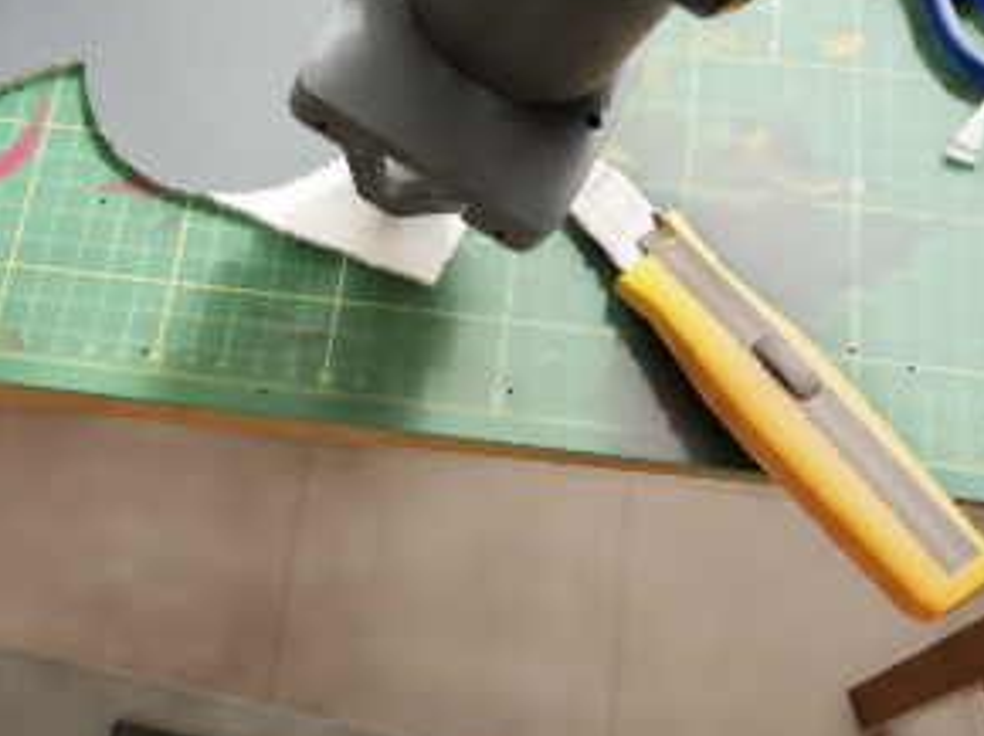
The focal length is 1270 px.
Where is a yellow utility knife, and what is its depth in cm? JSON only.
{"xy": [873, 500], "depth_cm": 32.4}
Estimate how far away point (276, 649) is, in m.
1.080
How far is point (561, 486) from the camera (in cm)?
112.3
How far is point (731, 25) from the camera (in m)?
0.401
